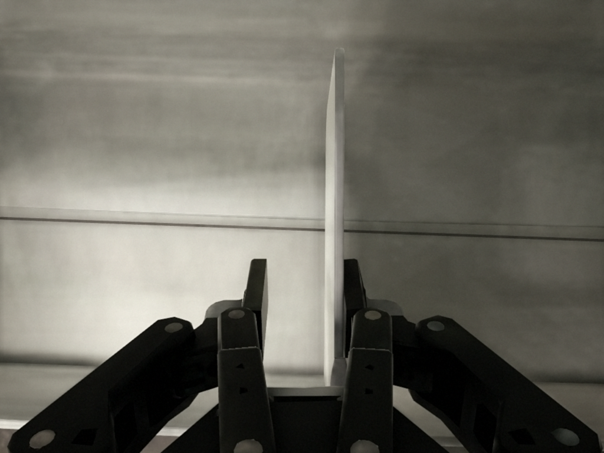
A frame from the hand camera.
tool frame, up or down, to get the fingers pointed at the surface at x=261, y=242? down
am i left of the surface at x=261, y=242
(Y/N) N
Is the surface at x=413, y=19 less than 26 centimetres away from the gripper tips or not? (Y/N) Y
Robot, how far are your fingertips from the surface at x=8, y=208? 17.1 centimetres
